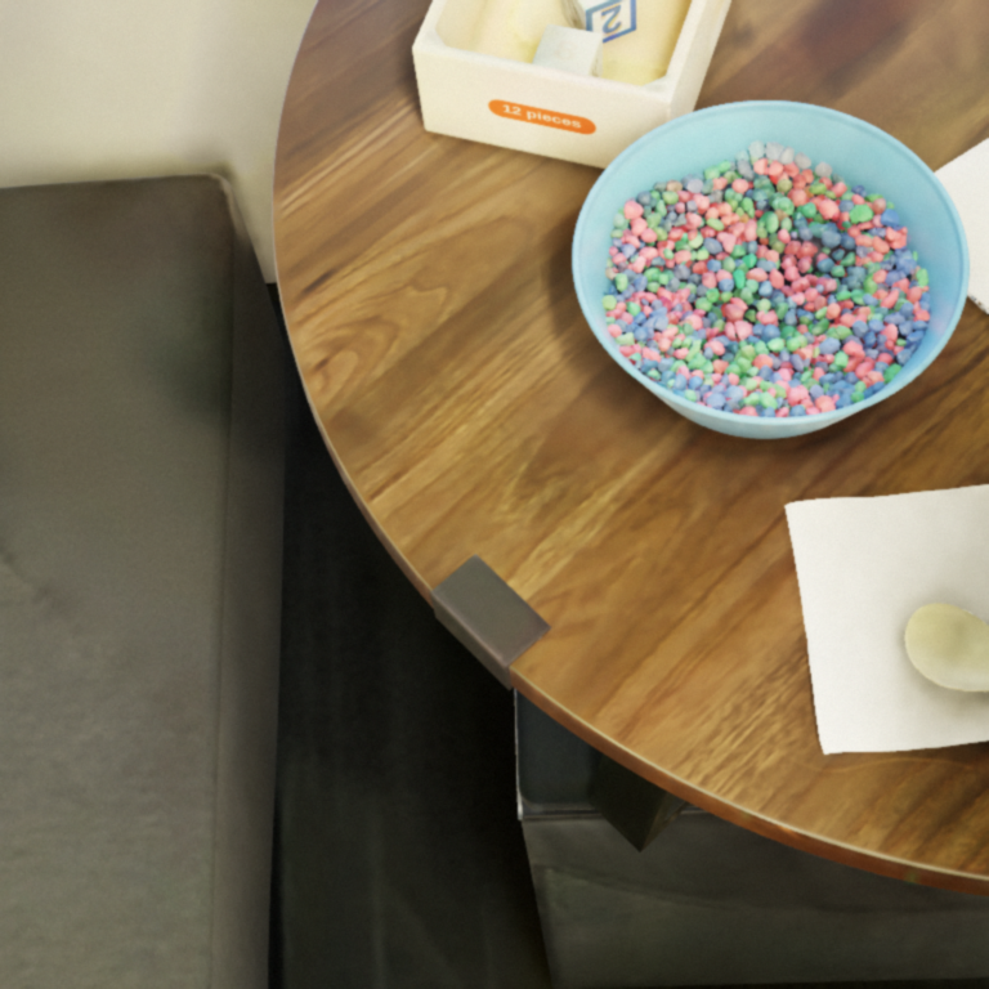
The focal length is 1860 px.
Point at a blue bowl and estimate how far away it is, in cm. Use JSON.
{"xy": [787, 121], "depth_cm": 87.1}
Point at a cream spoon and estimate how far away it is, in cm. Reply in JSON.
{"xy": [949, 635], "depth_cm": 80.0}
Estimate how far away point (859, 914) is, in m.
1.48
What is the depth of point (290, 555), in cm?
200.1
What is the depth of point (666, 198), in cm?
87.0
